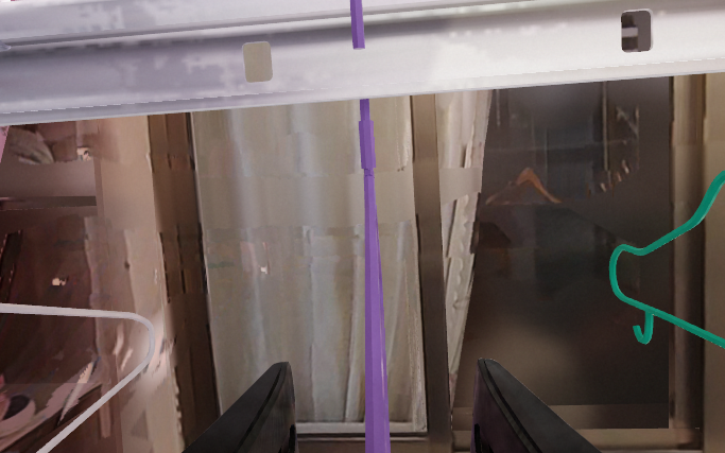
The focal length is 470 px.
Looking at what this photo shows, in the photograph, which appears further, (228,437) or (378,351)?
(378,351)

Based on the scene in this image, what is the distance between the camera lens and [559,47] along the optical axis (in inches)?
8.92

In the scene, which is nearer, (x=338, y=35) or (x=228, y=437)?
(x=228, y=437)

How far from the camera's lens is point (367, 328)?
156 mm

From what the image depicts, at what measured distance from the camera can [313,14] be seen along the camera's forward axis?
229mm

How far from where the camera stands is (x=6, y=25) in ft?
0.784

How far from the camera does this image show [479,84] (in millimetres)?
229

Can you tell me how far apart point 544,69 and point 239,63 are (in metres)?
0.154

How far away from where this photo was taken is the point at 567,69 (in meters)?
0.228

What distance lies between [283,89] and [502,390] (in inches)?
7.82

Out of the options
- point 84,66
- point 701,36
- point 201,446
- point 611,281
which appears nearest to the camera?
point 201,446

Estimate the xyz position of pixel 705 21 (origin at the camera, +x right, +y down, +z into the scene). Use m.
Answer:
(0.164, -0.098, 0.220)

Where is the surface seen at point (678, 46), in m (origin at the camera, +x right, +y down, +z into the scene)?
(0.153, -0.087, 0.222)

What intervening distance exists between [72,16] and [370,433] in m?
0.245

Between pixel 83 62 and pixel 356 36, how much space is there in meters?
0.151

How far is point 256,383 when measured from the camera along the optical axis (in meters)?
0.086

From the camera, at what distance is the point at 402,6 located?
22.5 cm
